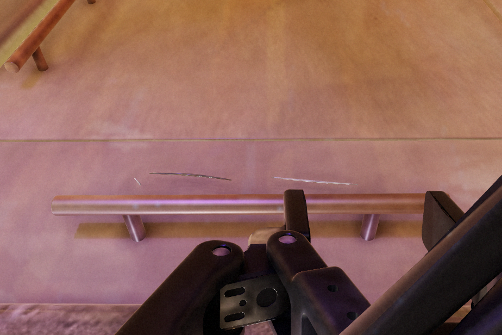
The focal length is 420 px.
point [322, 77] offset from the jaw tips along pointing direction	0.193 meters
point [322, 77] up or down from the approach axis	up
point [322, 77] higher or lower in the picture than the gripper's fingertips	higher
